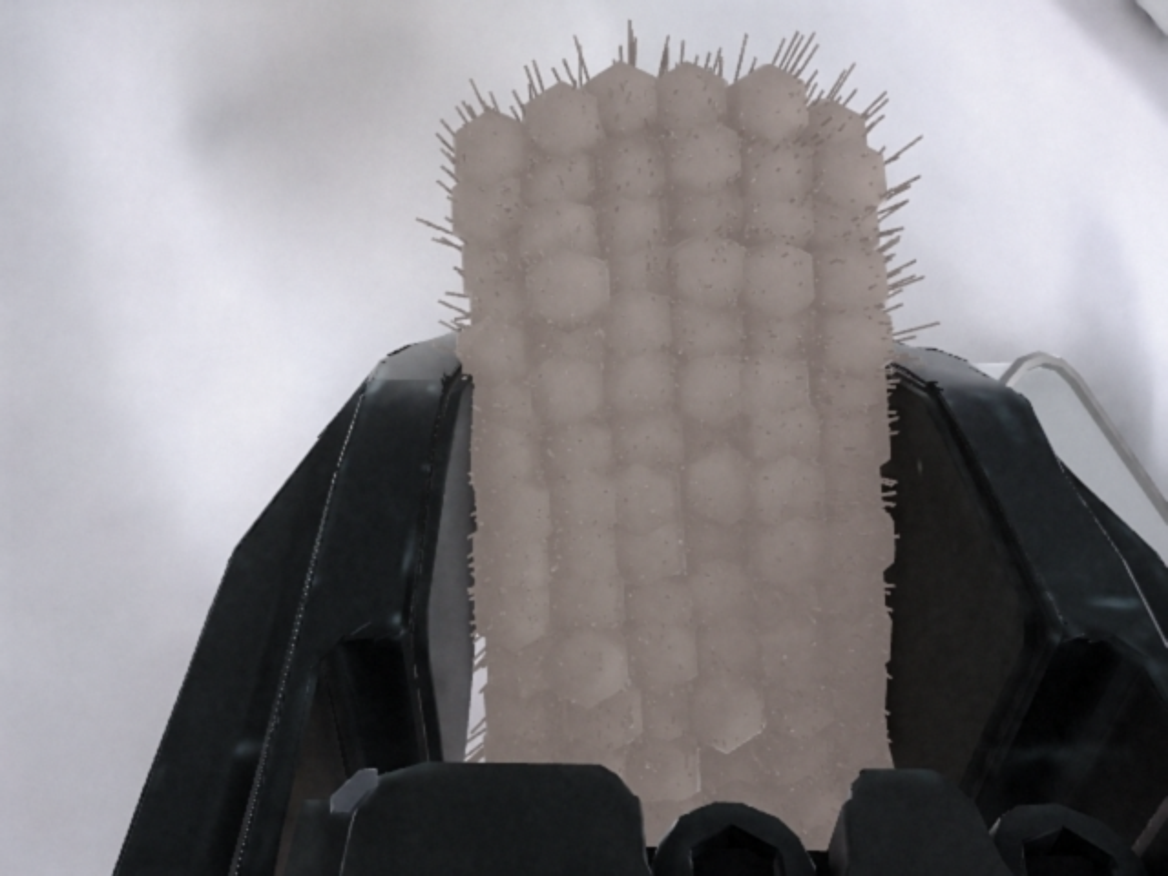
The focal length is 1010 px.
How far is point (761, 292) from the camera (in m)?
0.083
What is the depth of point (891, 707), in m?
0.085
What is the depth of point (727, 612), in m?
0.085
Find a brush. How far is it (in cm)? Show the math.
Position in the image: (663, 353)
Edges: (470, 457), (894, 420)
Size in pixels = √((894 − 470)² + (457 − 420)²) = 426 px
Physical size ≈ 3.6 cm
Distance from the camera = focal length × physical size / size in pixels = 1010 × 3.6 / 426 = 8.5 cm
